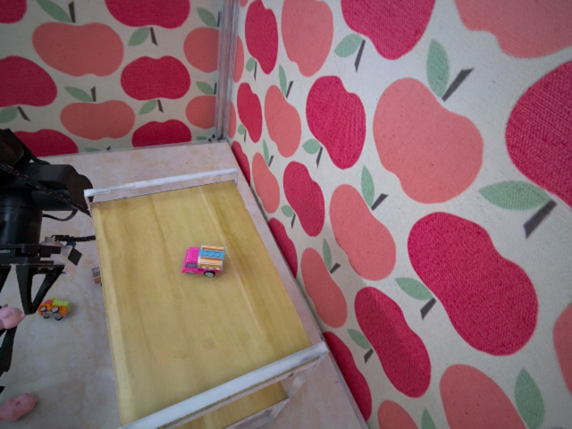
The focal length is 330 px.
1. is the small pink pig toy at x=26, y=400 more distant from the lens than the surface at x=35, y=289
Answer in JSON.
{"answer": false}
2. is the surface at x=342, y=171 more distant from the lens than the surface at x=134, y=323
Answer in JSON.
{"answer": true}
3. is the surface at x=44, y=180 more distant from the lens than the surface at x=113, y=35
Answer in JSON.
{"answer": false}
